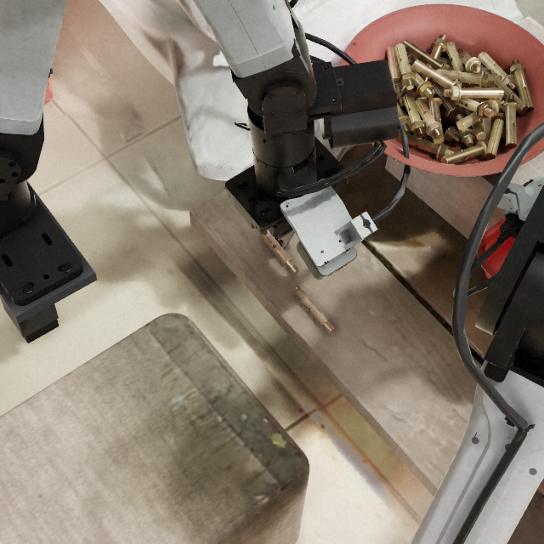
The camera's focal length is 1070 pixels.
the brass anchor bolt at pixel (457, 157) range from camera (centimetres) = 103
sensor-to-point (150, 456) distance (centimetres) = 88
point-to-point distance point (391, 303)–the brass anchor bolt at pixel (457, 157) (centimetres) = 16
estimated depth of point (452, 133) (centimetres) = 105
